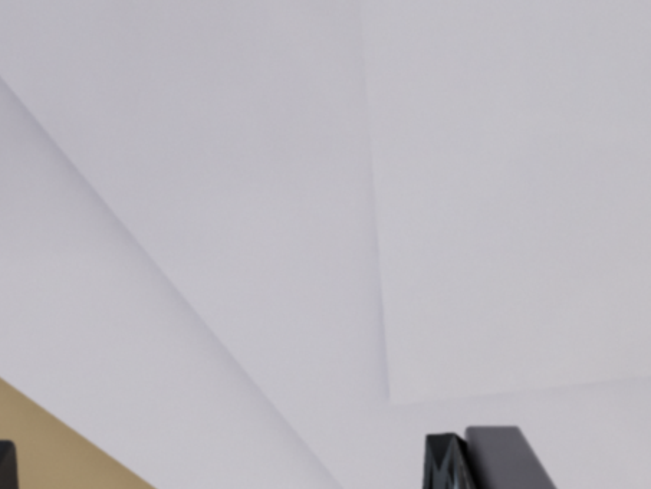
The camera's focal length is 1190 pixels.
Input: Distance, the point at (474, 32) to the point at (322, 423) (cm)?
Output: Straight line: 6.1 centimeters.
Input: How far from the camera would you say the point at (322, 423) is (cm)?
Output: It's roughly 16.6 centimeters from the lens.
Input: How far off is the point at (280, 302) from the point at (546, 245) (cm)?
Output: approx 3.4 centimeters
